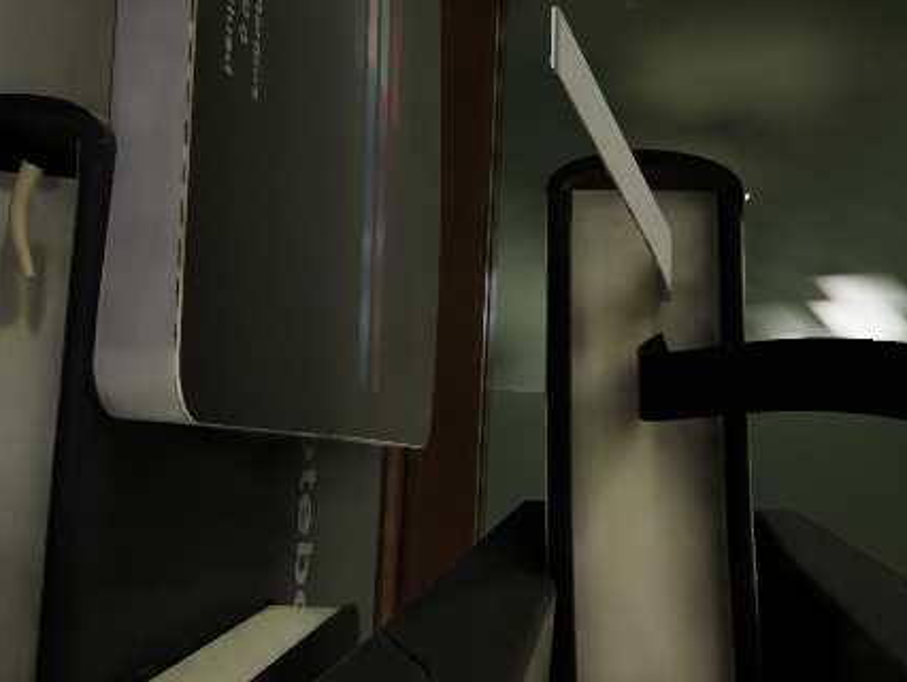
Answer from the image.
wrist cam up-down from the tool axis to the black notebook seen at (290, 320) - 0.2 cm up
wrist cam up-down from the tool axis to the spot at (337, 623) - 5.0 cm down
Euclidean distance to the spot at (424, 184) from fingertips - 20.6 cm
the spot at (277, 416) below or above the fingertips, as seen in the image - above
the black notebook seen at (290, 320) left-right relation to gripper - left
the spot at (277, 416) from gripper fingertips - 7.6 cm
